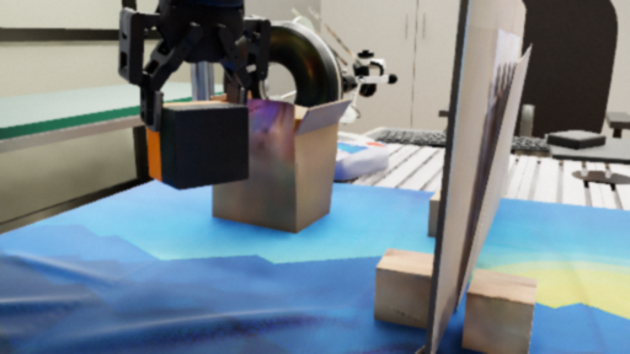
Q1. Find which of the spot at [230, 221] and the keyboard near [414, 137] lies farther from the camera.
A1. The keyboard near [414, 137] is the more distant one.

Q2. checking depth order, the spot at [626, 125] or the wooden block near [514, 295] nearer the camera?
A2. Closer: the wooden block near [514, 295]

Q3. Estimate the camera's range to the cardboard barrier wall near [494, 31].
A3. Roughly 44.7 cm.

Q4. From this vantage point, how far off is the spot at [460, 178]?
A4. I'd say 40.1 cm.

